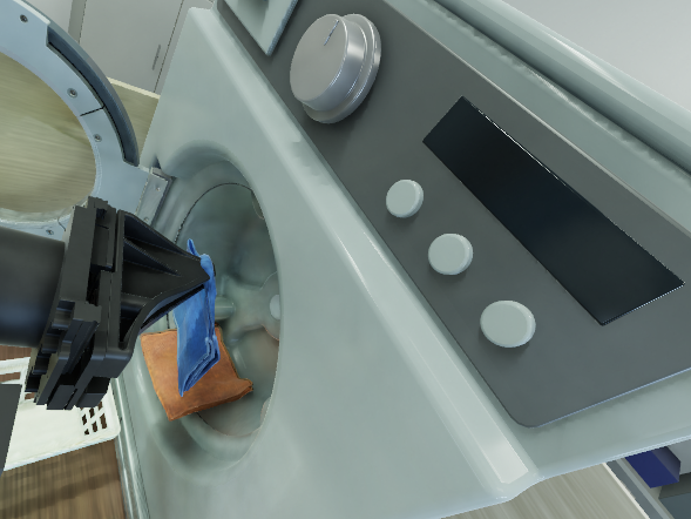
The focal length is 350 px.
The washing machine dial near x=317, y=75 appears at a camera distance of 18 cm.
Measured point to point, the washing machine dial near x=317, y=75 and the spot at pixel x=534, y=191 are 11 cm apart.
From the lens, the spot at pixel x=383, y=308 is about 15 cm away.
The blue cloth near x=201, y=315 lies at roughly 27 cm from the camera.
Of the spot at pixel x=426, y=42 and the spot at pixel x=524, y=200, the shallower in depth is the spot at pixel x=524, y=200.
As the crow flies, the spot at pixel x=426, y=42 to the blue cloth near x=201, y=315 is 23 cm.
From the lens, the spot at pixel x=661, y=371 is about 11 cm away.
